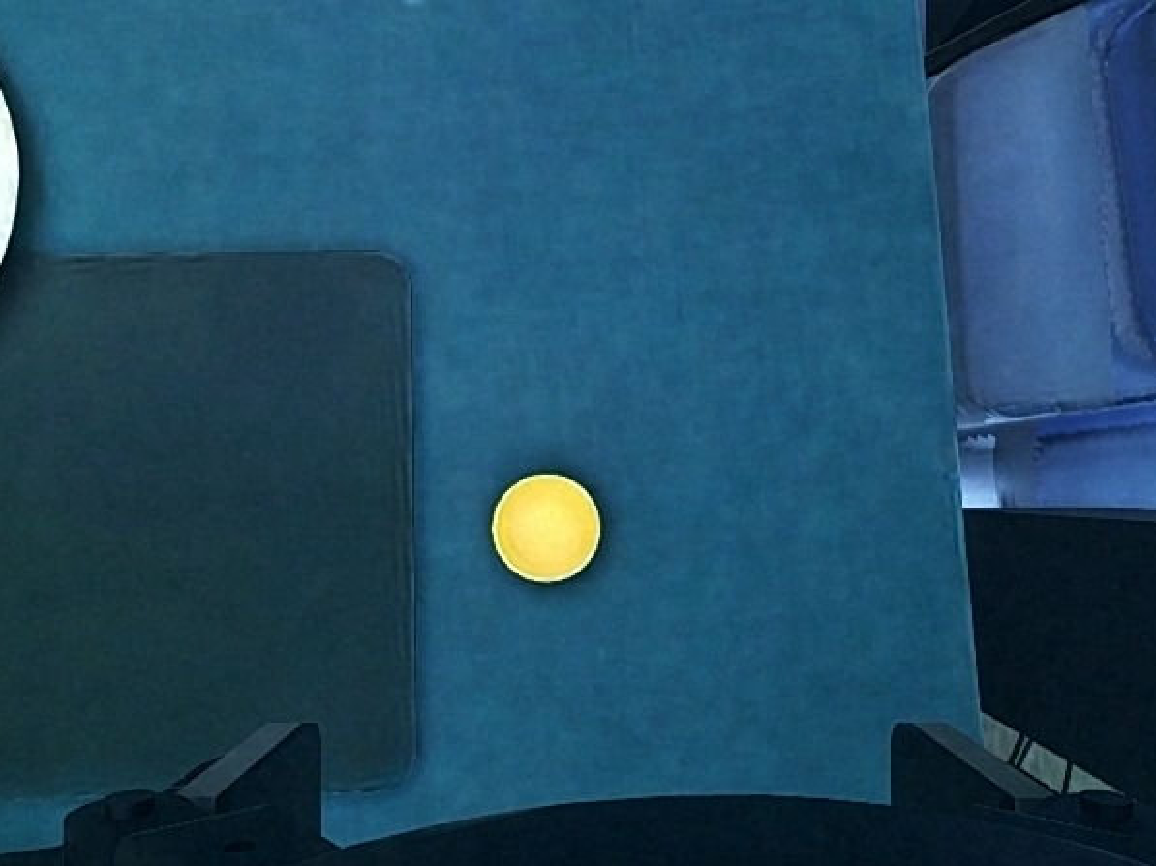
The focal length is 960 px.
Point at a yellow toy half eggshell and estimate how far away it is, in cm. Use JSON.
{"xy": [560, 543], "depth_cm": 43.3}
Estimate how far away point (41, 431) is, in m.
0.44
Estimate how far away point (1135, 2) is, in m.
0.57
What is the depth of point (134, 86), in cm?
44.2
